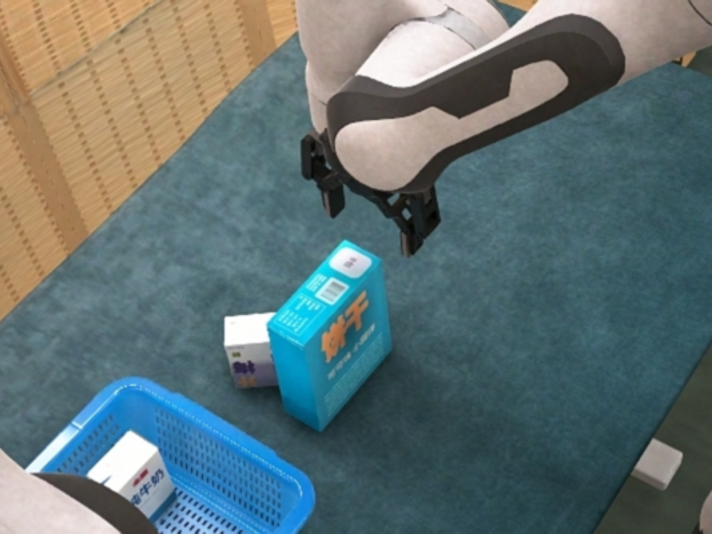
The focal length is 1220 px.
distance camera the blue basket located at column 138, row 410 1.29 metres
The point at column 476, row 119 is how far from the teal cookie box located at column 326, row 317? 0.44 metres
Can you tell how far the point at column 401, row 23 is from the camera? 0.94 metres
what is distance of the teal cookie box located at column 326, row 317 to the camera 1.24 metres
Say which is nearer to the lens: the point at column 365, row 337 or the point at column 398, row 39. the point at column 398, row 39
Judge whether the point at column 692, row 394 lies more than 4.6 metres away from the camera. no
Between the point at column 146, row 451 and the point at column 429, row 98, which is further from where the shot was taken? the point at column 146, row 451
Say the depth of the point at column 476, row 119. 0.84 metres
